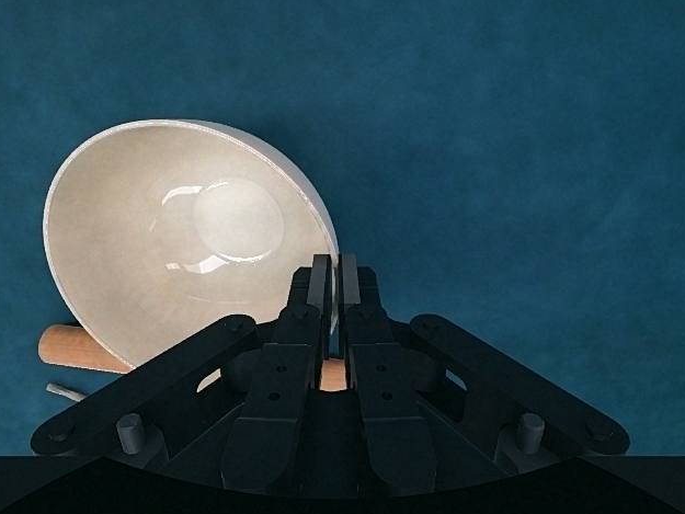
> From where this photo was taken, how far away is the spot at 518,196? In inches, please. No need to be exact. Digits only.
9
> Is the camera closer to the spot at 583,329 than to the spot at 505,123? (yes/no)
No
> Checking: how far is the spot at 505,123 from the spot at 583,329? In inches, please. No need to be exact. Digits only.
5
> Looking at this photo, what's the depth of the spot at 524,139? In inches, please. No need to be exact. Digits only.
9
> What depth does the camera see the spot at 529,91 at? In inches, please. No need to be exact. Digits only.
8
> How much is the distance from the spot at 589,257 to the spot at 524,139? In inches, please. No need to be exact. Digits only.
3
